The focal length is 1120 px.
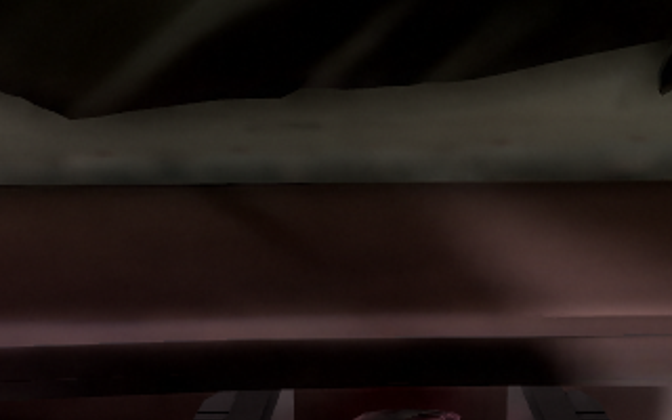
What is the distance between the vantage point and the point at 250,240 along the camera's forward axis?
18.1 centimetres

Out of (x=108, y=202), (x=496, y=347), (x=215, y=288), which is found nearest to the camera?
(x=496, y=347)

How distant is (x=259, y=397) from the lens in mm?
176

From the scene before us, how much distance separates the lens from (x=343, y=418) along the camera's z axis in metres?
0.225

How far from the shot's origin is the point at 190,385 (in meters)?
0.147

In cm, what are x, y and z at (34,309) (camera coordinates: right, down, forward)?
(-4.3, 1.4, 16.4)

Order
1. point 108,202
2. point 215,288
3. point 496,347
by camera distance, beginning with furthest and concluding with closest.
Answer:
point 108,202, point 215,288, point 496,347

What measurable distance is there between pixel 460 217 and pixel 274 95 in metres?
0.037

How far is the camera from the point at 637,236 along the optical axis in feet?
0.582

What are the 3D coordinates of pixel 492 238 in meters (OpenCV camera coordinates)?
(0.025, 0.005, 0.178)

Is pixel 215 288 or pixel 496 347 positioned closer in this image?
pixel 496 347

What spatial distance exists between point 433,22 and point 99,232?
65 mm

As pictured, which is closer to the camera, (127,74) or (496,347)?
(496,347)

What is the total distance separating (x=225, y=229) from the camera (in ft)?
0.608

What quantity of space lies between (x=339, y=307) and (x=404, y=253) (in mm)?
19

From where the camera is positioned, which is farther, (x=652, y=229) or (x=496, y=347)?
(x=652, y=229)

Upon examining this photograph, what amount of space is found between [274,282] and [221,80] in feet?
0.125

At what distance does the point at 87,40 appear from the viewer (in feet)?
0.594

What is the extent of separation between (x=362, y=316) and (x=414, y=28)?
0.163ft

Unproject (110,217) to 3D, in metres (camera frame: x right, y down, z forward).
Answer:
(-0.038, 0.001, 0.191)

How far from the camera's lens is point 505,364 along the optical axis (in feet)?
0.470

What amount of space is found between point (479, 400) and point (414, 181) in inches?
1.94

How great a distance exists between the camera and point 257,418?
0.545 feet
